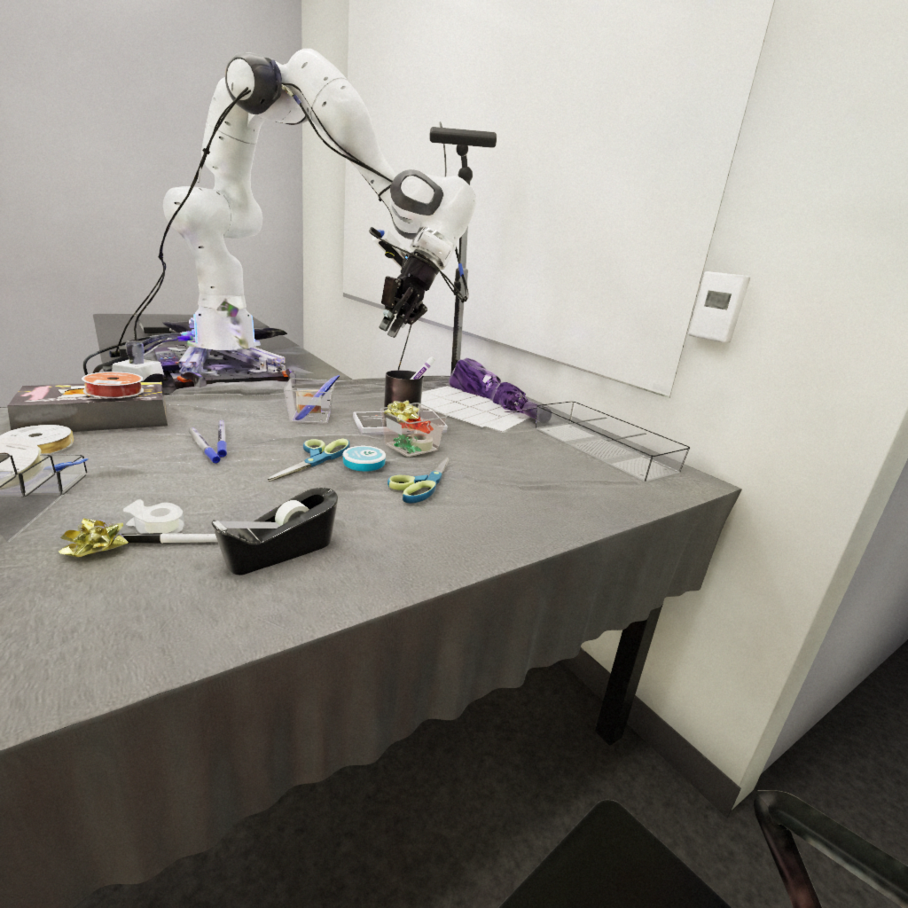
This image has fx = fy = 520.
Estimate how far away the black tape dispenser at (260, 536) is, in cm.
61.9
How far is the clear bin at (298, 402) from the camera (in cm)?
107.4
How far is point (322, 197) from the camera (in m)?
2.59
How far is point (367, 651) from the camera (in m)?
0.59
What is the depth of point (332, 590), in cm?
61.4
